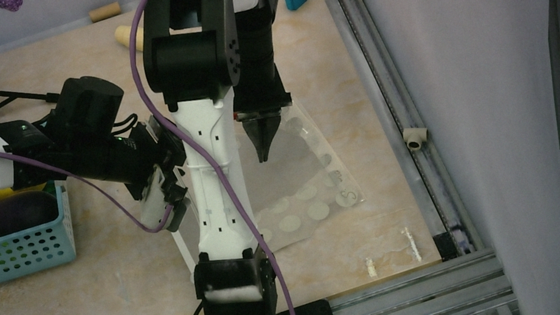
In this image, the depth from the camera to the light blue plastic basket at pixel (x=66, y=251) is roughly 1.76 m.
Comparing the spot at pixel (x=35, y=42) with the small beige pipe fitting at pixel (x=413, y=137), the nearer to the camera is the small beige pipe fitting at pixel (x=413, y=137).
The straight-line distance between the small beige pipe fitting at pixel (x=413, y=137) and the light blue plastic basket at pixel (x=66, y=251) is 0.50 m.
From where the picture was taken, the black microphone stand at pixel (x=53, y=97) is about 2.01 m away.
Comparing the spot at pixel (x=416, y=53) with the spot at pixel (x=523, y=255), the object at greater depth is the spot at pixel (x=416, y=53).
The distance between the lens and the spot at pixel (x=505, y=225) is 1.48 m.
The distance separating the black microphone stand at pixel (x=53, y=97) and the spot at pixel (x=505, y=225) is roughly 0.82 m.
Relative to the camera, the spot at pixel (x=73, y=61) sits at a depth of 2.09 m.
